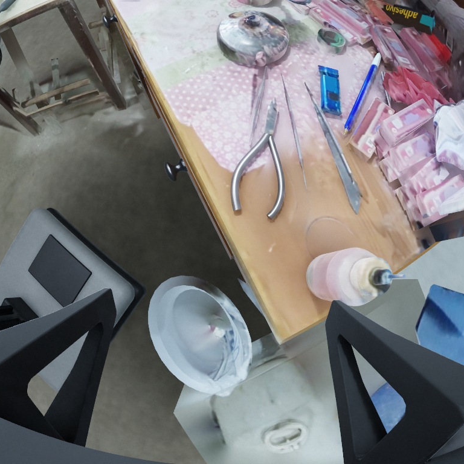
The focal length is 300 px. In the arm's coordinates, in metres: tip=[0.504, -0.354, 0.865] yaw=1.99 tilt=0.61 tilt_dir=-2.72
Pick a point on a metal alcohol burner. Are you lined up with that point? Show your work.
Metal alcohol burner: at (258, 29)
Where the gripper would land if it went straight down: (225, 278)
Error right in the image ≈ 0.024 m
Error up in the image ≈ 0.288 m
Image right, in the arm's axes = (cos(yaw), sin(yaw)) = (cos(1.99), sin(1.99)) = (-0.407, 0.913)
Image up, in the arm's axes = (-sin(yaw), cos(yaw)) = (-0.913, -0.407)
Move = error right * image right + error up * image up = 0.024 * (-0.407, 0.913) + 0.288 * (-0.913, -0.407) = (-0.273, -0.095) m
Goal = tip + move = (0.504, -0.354) + (-0.273, -0.095) = (0.231, -0.449) m
Distance to move = sqrt((-0.273)^2 + (-0.095)^2) = 0.289 m
Lined up (within 0.02 m)? 0.289 >= 0.02, so no
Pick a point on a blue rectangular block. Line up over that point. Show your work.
Blue rectangular block: at (333, 96)
Where the gripper would land if it went straight down: (225, 278)
Error right in the image ≈ 0.113 m
Error up in the image ≈ 0.214 m
Image right, in the arm's axes = (cos(yaw), sin(yaw)) = (cos(1.99), sin(1.99)) = (-0.407, 0.913)
Image up, in the arm's axes = (-sin(yaw), cos(yaw)) = (-0.913, -0.407)
Move = error right * image right + error up * image up = 0.113 * (-0.407, 0.913) + 0.214 * (-0.913, -0.407) = (-0.241, 0.016) m
Goal = tip + move = (0.504, -0.354) + (-0.241, 0.016) = (0.263, -0.338) m
Distance to move = sqrt((-0.241)^2 + 0.016^2) = 0.242 m
Lined up to begin with (within 0.02 m)? 0.242 >= 0.02, so no
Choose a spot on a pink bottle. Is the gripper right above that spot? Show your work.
Pink bottle: at (335, 283)
Where the gripper would land if it went straight down: (225, 278)
Error right in the image ≈ 0.081 m
Error up in the image ≈ 0.010 m
Image right, in the arm's axes = (cos(yaw), sin(yaw)) = (cos(1.99), sin(1.99)) = (-0.407, 0.913)
Image up, in the arm's axes = (-sin(yaw), cos(yaw)) = (-0.913, -0.407)
Move = error right * image right + error up * image up = 0.081 * (-0.407, 0.913) + 0.010 * (-0.913, -0.407) = (-0.042, 0.070) m
Goal = tip + move = (0.504, -0.354) + (-0.042, 0.070) = (0.462, -0.284) m
Distance to move = sqrt((-0.042)^2 + 0.070^2) = 0.082 m
Lined up (within 0.02 m)? 0.082 >= 0.02, so no
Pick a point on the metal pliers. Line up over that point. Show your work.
Metal pliers: at (274, 105)
Where the gripper would land if it went straight down: (225, 278)
Error right in the image ≈ 0.045 m
Error up in the image ≈ 0.194 m
Image right, in the arm's axes = (cos(yaw), sin(yaw)) = (cos(1.99), sin(1.99)) = (-0.407, 0.913)
Image up, in the arm's axes = (-sin(yaw), cos(yaw)) = (-0.913, -0.407)
Move = error right * image right + error up * image up = 0.045 * (-0.407, 0.913) + 0.194 * (-0.913, -0.407) = (-0.195, -0.038) m
Goal = tip + move = (0.504, -0.354) + (-0.195, -0.038) = (0.309, -0.392) m
Distance to move = sqrt((-0.195)^2 + (-0.038)^2) = 0.199 m
Lined up to begin with (within 0.02 m)? 0.199 >= 0.02, so no
